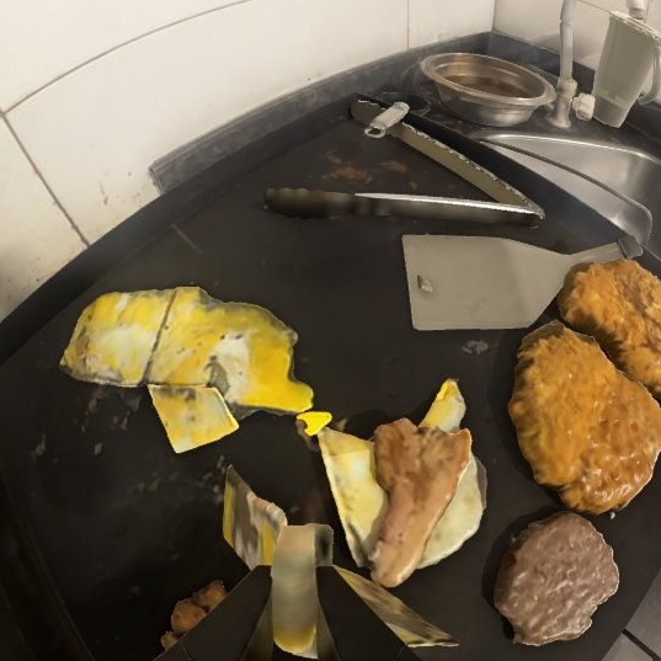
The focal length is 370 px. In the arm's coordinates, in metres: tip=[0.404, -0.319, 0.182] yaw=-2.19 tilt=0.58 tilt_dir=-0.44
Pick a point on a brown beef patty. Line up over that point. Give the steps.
Brown beef patty: pixel (559, 563)
Where the gripper would land: (328, 550)
Error right in the picture ~ 0.154 m
Error up in the picture ~ -0.032 m
Picture right, in the arm's axes = (cos(yaw), sin(yaw)) = (cos(-2.19), sin(-2.19)) = (-0.580, -0.814)
Picture up, in the arm's axes = (-sin(yaw), cos(yaw)) = (0.814, -0.580)
Move = error right * picture right + error up * picture up = 0.154 * (-0.580, -0.814) + (-0.032) * (0.814, -0.580) = (-0.115, -0.107) m
Goal = tip + move = (0.404, -0.319) + (-0.115, -0.107) = (0.289, -0.426) m
Distance to move = sqrt((-0.115)**2 + (-0.107)**2) = 0.157 m
Lined up already (within 0.02 m)? 0.157 >= 0.02, so no
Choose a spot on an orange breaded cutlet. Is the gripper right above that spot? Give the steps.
Orange breaded cutlet: pixel (616, 443)
Where the gripper would land: (328, 550)
Error right in the picture ~ 0.210 m
Error up in the picture ~ 0.041 m
Picture right, in the arm's axes = (cos(yaw), sin(yaw)) = (cos(-2.19), sin(-2.19)) = (-0.580, -0.814)
Picture up, in the arm's axes = (-sin(yaw), cos(yaw)) = (0.814, -0.580)
Move = error right * picture right + error up * picture up = 0.210 * (-0.580, -0.814) + 0.041 * (0.814, -0.580) = (-0.088, -0.195) m
Goal = tip + move = (0.404, -0.319) + (-0.088, -0.195) = (0.316, -0.514) m
Distance to move = sqrt((-0.088)**2 + (-0.195)**2) = 0.214 m
Lined up (within 0.02 m)? 0.214 >= 0.02, so no
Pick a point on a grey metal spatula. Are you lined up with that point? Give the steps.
Grey metal spatula: pixel (448, 267)
Where the gripper would land: (328, 550)
Error right in the picture ~ 0.116 m
Error up in the picture ~ 0.225 m
Picture right, in the arm's axes = (cos(yaw), sin(yaw)) = (cos(-2.19), sin(-2.19)) = (-0.580, -0.814)
Picture up, in the arm's axes = (-sin(yaw), cos(yaw)) = (0.814, -0.580)
Move = error right * picture right + error up * picture up = 0.116 * (-0.580, -0.814) + 0.225 * (0.814, -0.580) = (0.116, -0.225) m
Goal = tip + move = (0.404, -0.319) + (0.116, -0.225) = (0.520, -0.544) m
Distance to move = sqrt(0.116**2 + (-0.225)**2) = 0.253 m
Lined up (within 0.02 m)? 0.253 >= 0.02, so no
